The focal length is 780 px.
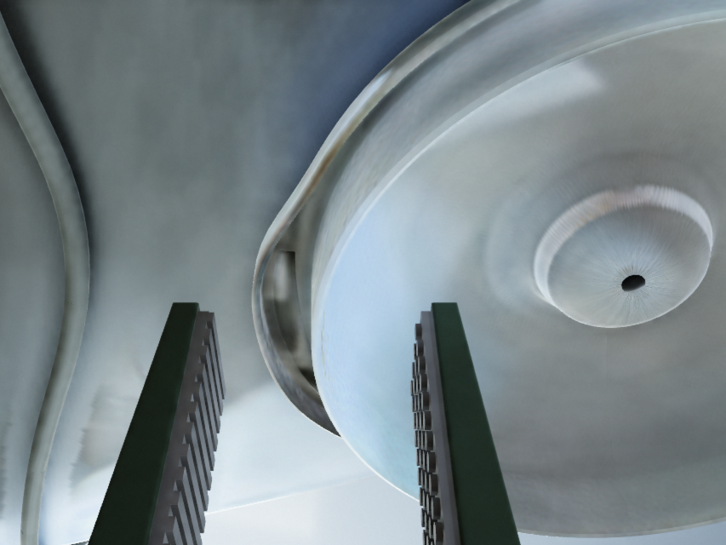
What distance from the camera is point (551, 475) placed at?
0.207 meters

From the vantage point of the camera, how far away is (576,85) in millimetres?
151

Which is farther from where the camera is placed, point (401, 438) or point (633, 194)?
point (401, 438)

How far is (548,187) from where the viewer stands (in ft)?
0.551

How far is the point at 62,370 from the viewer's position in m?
0.198

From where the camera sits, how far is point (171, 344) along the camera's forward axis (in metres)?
0.134

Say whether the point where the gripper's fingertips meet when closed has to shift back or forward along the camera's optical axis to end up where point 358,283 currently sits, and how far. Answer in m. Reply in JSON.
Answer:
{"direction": "forward", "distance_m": 0.023}

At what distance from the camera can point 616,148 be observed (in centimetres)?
16.3

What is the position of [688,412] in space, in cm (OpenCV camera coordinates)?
(8.5, 3.6, 20.4)

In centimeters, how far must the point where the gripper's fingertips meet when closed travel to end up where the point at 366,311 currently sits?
3.2

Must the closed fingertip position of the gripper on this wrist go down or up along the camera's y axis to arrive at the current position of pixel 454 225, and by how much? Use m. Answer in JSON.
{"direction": "up", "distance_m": 0.026}

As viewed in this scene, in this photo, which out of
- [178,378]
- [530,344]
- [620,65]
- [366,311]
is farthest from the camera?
[530,344]

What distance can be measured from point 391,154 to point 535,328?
0.086 metres

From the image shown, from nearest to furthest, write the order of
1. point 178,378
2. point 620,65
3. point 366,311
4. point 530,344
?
point 178,378
point 620,65
point 366,311
point 530,344

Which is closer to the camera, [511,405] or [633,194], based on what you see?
[633,194]

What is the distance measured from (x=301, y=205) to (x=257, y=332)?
0.034m

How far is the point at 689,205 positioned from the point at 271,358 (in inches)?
3.69

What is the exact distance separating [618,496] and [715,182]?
85 mm

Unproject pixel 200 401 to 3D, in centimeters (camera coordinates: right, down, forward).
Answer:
(-2.7, 2.1, 12.8)

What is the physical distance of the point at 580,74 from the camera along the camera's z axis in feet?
0.489

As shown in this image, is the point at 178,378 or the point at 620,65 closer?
the point at 178,378

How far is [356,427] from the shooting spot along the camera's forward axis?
17.4 cm

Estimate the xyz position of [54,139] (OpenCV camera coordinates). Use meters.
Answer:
(-0.063, -0.027, 0.156)

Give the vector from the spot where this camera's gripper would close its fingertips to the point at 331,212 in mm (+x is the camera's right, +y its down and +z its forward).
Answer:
(3, -27, -5)

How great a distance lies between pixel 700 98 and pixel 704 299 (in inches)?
2.25

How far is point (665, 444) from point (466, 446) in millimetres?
110

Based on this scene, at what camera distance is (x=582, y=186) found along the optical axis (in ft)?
0.538
